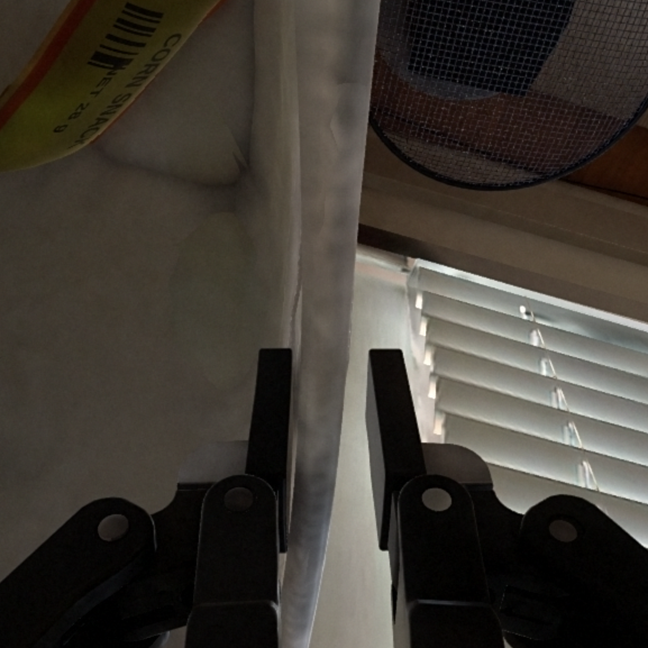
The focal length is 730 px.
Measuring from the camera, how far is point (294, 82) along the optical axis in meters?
0.285

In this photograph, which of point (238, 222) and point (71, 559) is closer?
point (71, 559)

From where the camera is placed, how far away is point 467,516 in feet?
0.376

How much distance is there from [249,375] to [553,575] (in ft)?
0.733

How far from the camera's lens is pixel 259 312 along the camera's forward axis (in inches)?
13.63

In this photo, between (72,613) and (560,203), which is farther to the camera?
(560,203)

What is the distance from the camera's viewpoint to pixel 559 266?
1025 millimetres

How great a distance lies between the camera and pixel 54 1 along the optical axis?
1.150 ft

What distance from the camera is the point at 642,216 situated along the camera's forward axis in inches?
48.36

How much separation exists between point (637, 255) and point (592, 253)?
0.070 meters

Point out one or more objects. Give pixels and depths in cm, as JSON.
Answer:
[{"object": "snack packet", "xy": [125, 53], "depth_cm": 30.0}]

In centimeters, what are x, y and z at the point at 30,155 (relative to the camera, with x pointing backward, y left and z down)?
(-32.7, 13.3, -7.7)

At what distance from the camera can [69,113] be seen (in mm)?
314

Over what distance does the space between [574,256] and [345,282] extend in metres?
1.034

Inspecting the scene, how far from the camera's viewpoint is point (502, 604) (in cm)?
11.9

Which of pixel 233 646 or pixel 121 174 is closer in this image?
pixel 233 646

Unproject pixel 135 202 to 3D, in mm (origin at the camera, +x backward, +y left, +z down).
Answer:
(-405, 106, -68)

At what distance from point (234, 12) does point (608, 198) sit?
100.5cm
